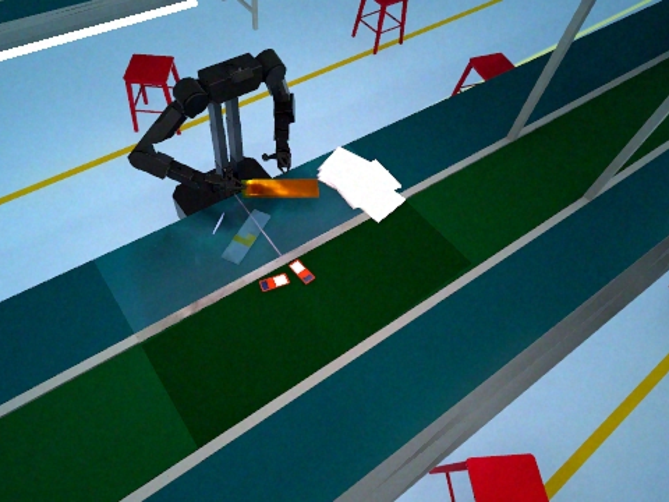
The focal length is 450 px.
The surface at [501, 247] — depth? 2.21m
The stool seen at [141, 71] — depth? 3.10m
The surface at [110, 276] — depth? 1.89m
